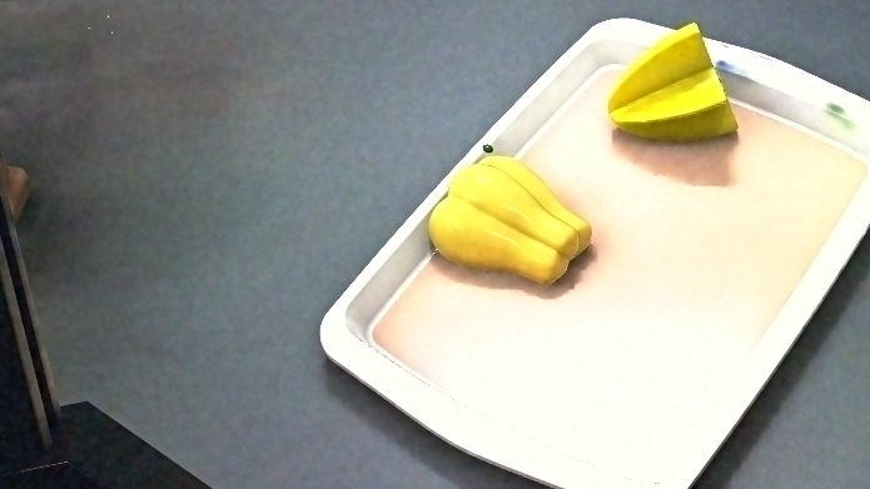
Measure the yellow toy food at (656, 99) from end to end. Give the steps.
Real span ≈ 4.7 cm
Edge pixels: (611, 118), (718, 74)
Span in the image = √((718 − 611)² + (118 − 74)²) = 116 px
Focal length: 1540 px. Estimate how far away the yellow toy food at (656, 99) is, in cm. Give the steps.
Depth = focal length × real span / span in the image = 1540 × 4.7 / 116 = 62.4 cm
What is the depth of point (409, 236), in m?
0.593
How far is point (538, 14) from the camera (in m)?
0.704
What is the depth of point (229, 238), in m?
0.618
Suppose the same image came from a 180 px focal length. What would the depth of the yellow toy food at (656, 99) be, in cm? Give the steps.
Depth = focal length × real span / span in the image = 180 × 4.7 / 116 = 7.3 cm
